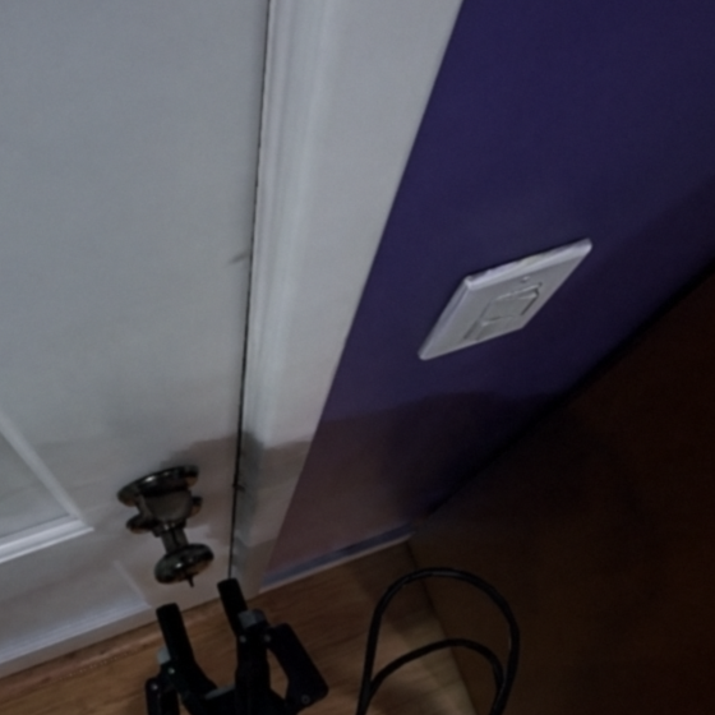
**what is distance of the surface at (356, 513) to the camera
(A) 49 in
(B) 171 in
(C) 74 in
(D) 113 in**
(A)

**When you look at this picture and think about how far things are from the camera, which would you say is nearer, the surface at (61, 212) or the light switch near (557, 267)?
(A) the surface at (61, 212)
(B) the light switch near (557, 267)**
(A)

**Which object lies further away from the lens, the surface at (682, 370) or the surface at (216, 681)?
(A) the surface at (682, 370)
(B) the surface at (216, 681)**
(B)

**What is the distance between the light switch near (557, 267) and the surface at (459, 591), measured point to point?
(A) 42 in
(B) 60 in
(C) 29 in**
(A)

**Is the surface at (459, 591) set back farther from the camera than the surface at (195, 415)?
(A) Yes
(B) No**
(A)

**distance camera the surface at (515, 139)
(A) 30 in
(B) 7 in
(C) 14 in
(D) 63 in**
(C)

